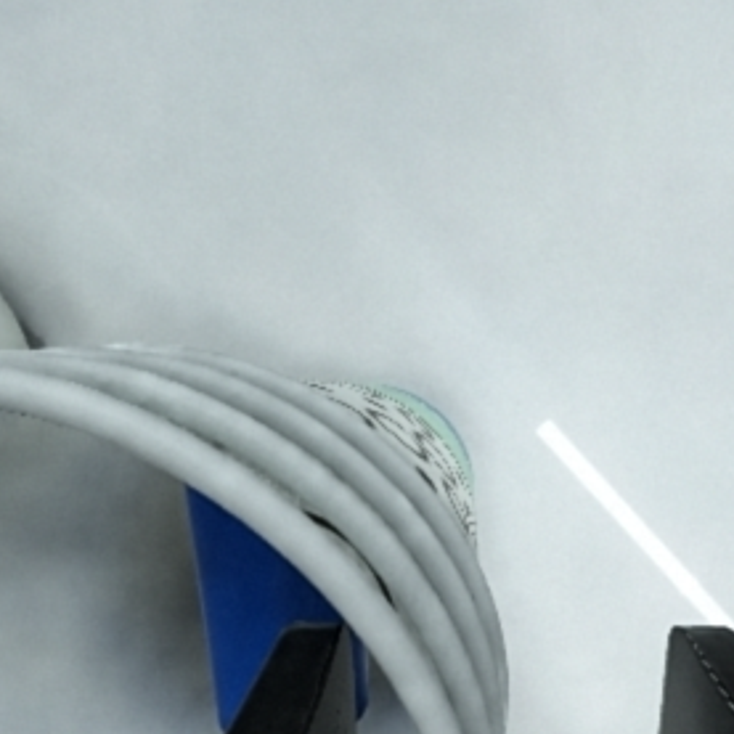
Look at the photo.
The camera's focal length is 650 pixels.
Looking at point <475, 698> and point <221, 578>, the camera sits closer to point <475, 698>.
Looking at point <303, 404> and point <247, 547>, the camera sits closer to point <303, 404>.
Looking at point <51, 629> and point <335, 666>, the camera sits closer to point <335, 666>.
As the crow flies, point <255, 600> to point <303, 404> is 4.7 centimetres.
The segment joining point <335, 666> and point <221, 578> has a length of 5.3 centimetres.
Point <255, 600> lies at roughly 10.6 centimetres from the camera.
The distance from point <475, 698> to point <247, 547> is 5.8 centimetres.
